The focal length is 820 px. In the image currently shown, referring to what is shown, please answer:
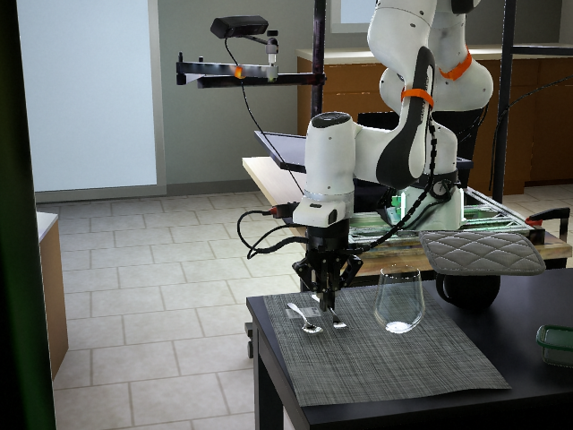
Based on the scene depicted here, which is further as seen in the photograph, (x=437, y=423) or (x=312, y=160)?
(x=312, y=160)

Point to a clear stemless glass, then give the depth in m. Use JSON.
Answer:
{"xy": [406, 283], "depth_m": 1.409}

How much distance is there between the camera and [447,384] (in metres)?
1.259

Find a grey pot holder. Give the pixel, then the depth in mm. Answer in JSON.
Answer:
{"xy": [491, 261], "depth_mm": 1484}

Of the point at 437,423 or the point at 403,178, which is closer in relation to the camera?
the point at 437,423

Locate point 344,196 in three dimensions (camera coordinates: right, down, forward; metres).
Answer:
(0.100, -0.032, 1.423)

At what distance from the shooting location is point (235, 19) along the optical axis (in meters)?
1.607

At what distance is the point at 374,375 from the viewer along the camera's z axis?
1299 mm

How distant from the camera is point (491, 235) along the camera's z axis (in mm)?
1613

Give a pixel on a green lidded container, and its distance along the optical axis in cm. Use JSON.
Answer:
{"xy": [572, 356], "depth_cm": 131.3}

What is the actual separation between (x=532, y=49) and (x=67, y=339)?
1.979m

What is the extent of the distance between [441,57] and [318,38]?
1.207 feet

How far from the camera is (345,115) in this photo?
1419 mm

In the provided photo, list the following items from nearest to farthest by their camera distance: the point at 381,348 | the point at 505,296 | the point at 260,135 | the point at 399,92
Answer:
the point at 381,348, the point at 505,296, the point at 399,92, the point at 260,135

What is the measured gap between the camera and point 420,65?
144.7 cm

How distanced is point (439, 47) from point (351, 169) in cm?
48.5

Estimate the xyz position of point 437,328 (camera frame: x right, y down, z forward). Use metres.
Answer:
(0.270, 0.203, 1.474)

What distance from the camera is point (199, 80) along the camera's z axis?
79.90 inches

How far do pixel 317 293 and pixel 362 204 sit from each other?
0.658 m

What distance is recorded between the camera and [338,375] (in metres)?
1.299
